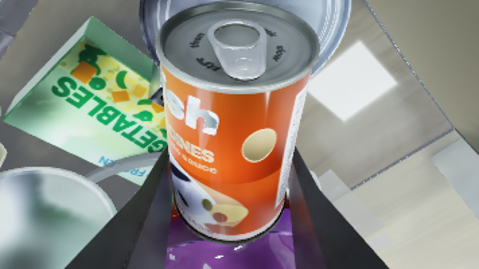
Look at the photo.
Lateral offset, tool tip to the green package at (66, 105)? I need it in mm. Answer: 81 mm to the left
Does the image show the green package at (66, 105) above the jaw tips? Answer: yes
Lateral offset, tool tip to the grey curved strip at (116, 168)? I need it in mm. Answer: 66 mm to the left
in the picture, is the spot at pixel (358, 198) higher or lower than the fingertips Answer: lower
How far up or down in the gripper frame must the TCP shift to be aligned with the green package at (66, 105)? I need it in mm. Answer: 16 mm up
